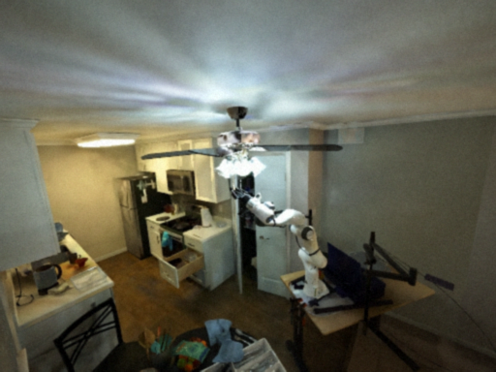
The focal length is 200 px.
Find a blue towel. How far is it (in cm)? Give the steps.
Pixel: (214, 327)
Edges: (220, 318), (229, 362)
Apparent span = √((229 − 220)² + (362 − 318)²) = 45 px
True span ≈ 35.2 cm
Distance = focal length × true span ÷ apparent span = 200 × 35.2 ÷ 45 = 156.4 cm
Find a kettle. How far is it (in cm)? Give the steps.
Pixel: (45, 275)
Edges: (45, 264), (51, 288)
Apparent span = √((51 − 45)² + (288 − 264)²) = 25 px
True span ≈ 23.2 cm
Distance = focal length × true span ÷ apparent span = 200 × 23.2 ÷ 25 = 185.6 cm
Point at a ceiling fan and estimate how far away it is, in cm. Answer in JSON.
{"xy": [184, 151], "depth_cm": 135.6}
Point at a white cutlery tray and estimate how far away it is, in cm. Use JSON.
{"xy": [279, 366], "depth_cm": 126.7}
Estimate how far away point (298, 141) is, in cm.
233.0
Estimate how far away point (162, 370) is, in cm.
127.0
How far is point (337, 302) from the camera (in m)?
1.666
